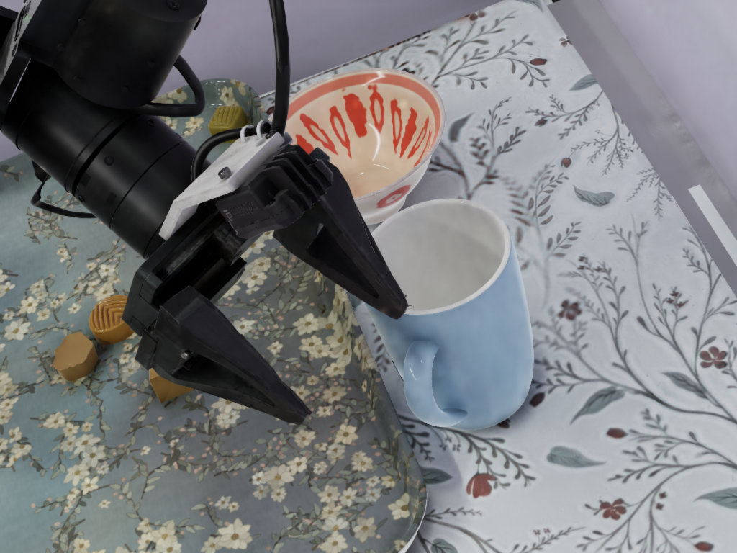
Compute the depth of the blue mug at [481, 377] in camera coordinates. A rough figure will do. 88cm
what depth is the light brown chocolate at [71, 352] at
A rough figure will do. 102cm
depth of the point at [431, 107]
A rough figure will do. 103cm
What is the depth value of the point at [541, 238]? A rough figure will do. 101cm
